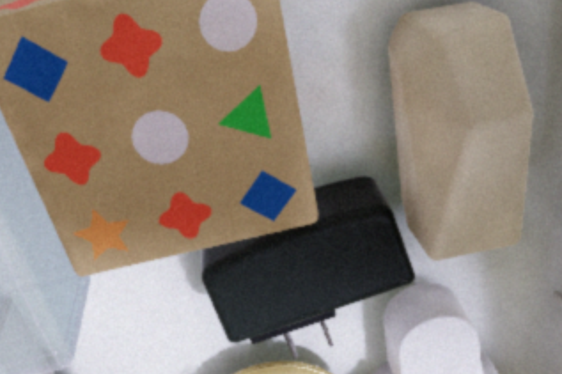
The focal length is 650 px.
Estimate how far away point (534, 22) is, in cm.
17.6
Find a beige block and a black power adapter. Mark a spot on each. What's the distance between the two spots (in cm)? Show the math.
Beige block: pixel (458, 91), depth ≈ 14.6 cm
Black power adapter: pixel (309, 272), depth ≈ 18.8 cm
Difference in the image plane ≈ 5.0 cm
Depth difference = 18.8 − 14.6 = 4.2 cm
Total distance = √(difference in the image plane² + depth difference²) = √(5.0² + 4.2²) = 6.5 cm
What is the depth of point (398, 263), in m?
0.189
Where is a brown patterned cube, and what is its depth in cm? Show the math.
Position in the image: (178, 98)
Edges: (11, 131), (292, 66)
Size in pixels = √((292 − 11)² + (131 − 66)²) = 288 px
Actual size ≈ 5.5 cm
Distance = focal length × actual size ÷ size in pixels = 650 × 5.5 ÷ 288 = 12.4 cm
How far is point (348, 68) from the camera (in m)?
0.179
